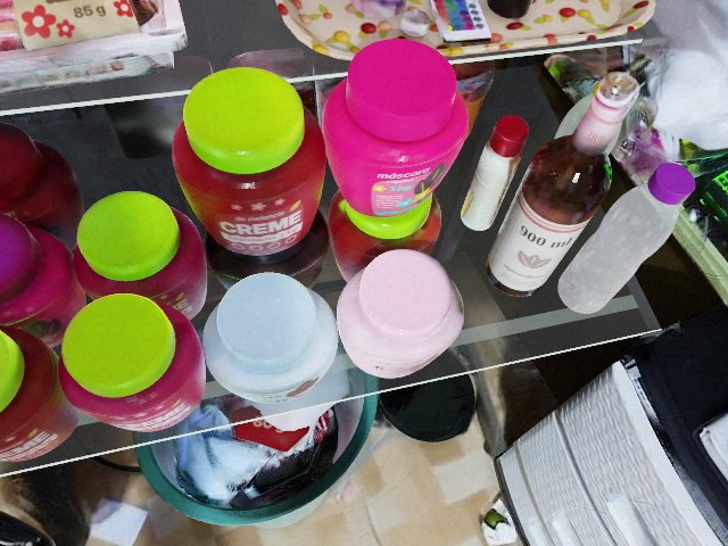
The surface at (146, 205) has a depth from the camera of 579 millimeters.
Of the two, the pink jar seen at (378, 188) and the surface at (622, 514), the farther is the surface at (622, 514).
Depth comparison of the surface at (76, 67) and the surface at (551, 81): the farther is the surface at (551, 81).
The extra depth of the surface at (188, 482) over the surface at (363, 67) is 402 millimeters.
